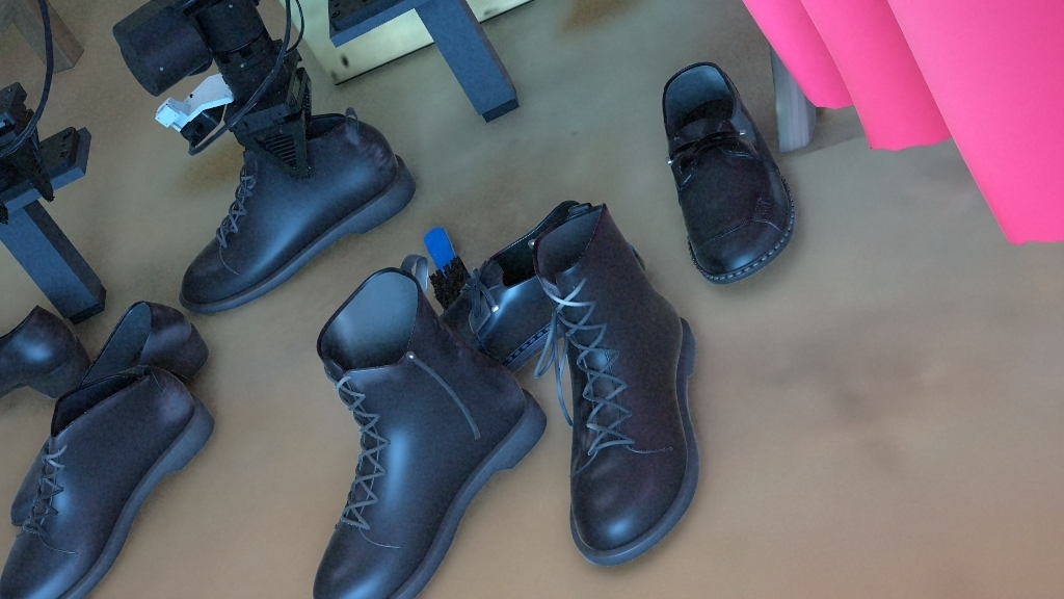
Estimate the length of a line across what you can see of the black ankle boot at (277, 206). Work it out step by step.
Physical size ≈ 23.8 cm
Opposite edges: (195, 257), (387, 141)
Apparent size = √((387 - 195)² + (257 - 141)²) = 224 px
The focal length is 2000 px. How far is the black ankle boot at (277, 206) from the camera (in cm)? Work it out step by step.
Distance from the camera = focal length × physical size / apparent size = 2000 × 23.8 / 224 = 212.5 cm
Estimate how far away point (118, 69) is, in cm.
260.6
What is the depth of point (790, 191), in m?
1.694
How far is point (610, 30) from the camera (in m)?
2.079
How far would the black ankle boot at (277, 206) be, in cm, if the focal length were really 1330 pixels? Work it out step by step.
Distance from the camera = focal length × physical size / apparent size = 1330 × 23.8 / 224 = 141.3 cm
